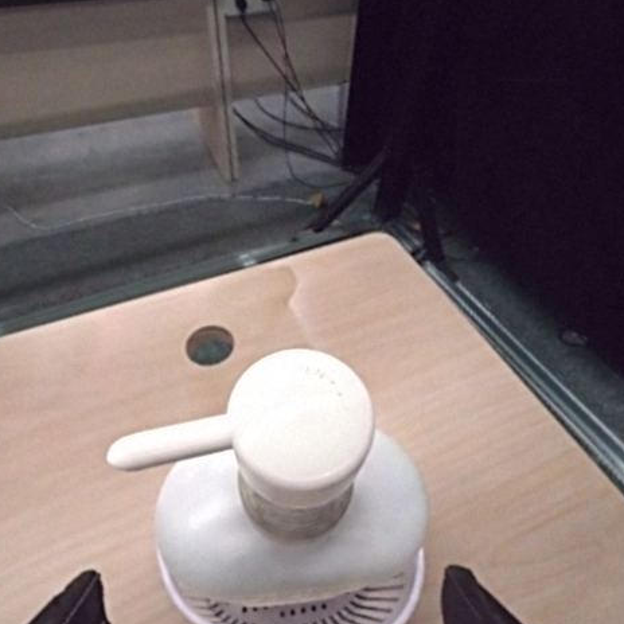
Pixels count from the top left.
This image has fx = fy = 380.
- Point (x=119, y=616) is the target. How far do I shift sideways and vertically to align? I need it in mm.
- 105 millimetres to the left / 182 millimetres down
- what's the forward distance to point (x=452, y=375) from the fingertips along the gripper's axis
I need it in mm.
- about 261 millimetres
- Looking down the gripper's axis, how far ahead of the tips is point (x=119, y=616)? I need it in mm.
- about 114 millimetres
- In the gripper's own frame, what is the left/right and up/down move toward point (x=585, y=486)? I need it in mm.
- 245 millimetres to the right / 139 millimetres down
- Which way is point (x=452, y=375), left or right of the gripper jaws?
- right
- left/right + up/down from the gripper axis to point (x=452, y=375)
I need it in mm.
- 168 millimetres to the right / 85 millimetres down
